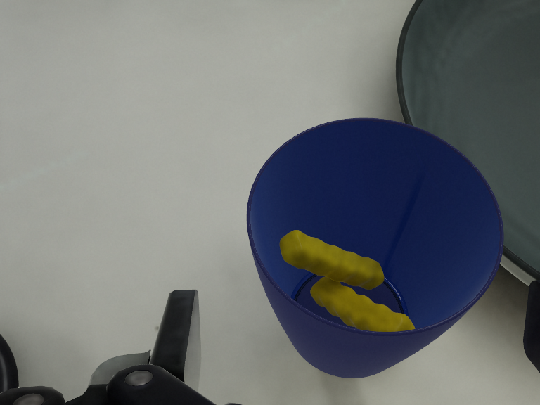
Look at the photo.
[INFO] remaining stroke from the jaw tips to the surface at (77, 42): 20.6 cm.
[INFO] shift to point the jaws at the surface at (77, 42): Left by 12.3 cm, up by 5.7 cm.
[INFO] the toy fry located at (366, 268) lateral offset from jaws: Right by 1.8 cm.
